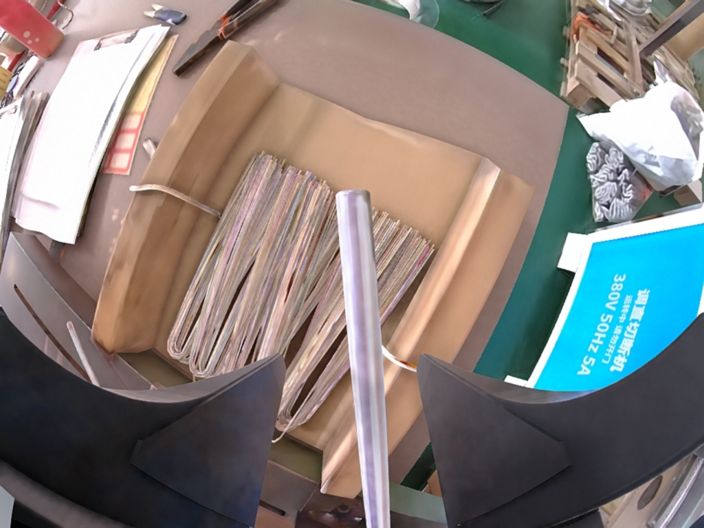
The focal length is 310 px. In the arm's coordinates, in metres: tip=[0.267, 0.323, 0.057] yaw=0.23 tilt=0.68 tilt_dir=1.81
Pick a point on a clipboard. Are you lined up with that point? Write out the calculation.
Clipboard: at (46, 196)
Going straight down, the gripper lands at: (351, 352)
Error right in the image ≈ -0.394 m
Error up in the image ≈ 0.136 m
Image right, in the arm's axes = (cos(yaw), sin(yaw)) = (cos(0.23), sin(0.23)) = (0.974, 0.228)
Image up, in the arm's axes = (-sin(yaw), cos(yaw)) = (-0.228, 0.974)
Move = error right × image right + error up × image up = -0.394 × (0.974, 0.228) + 0.136 × (-0.228, 0.974) = (-0.415, 0.043) m
Goal = tip + move = (0.267, 0.323) + (-0.415, 0.043) = (-0.148, 0.366) m
Length of the move = √((-0.415)² + 0.043²) = 0.417 m
Lined up (within 0.02 m)? 0.417 ≥ 0.02, so no
